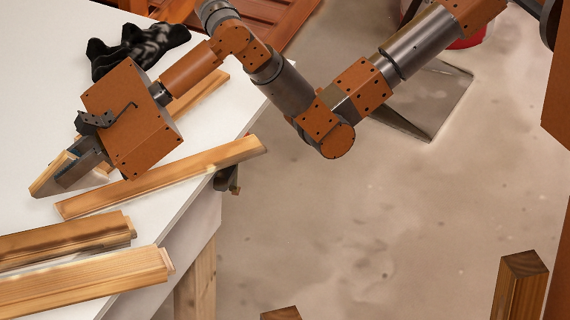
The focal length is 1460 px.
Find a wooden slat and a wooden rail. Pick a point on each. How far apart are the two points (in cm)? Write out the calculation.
Wooden slat: pixel (107, 193), depth ≈ 201.5 cm
Wooden rail: pixel (69, 290), depth ≈ 184.6 cm
Difference across the image ≈ 12.2 cm
Depth difference = 201.5 − 184.6 = 16.9 cm
Distance = √(difference across the image² + depth difference²) = √(12.2² + 16.9²) = 20.8 cm
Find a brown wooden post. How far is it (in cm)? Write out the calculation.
Pixel: (514, 283)
Edges: (496, 281), (545, 290)
Span in the image = √((545 − 496)² + (290 − 281)²) = 50 px
True span ≈ 6.1 cm
Distance from the camera = focal length × true span / span in the image = 1460 × 6.1 / 50 = 178.1 cm
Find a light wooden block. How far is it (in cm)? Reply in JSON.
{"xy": [44, 186], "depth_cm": 193.8}
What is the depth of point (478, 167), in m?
3.473
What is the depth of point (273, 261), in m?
3.197
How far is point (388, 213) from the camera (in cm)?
333.4
